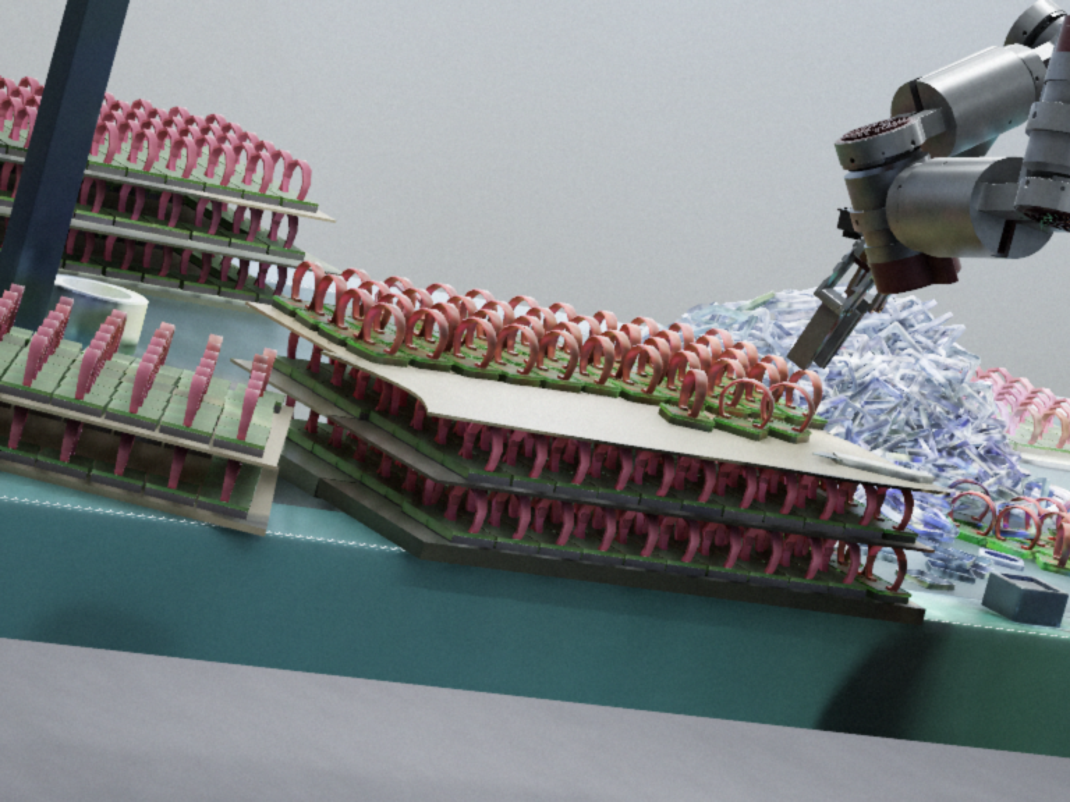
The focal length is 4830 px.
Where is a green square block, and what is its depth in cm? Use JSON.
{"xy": [753, 430], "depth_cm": 424.7}
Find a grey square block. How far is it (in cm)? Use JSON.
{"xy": [1041, 602], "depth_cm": 441.6}
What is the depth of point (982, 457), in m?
4.94
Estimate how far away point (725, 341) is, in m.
4.51
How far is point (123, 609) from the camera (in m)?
3.86
